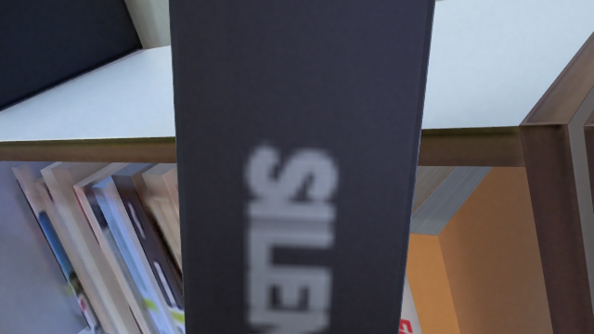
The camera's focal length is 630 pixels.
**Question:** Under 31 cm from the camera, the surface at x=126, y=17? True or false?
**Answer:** false

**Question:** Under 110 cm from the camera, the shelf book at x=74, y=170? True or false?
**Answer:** true

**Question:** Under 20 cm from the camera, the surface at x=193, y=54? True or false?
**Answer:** true

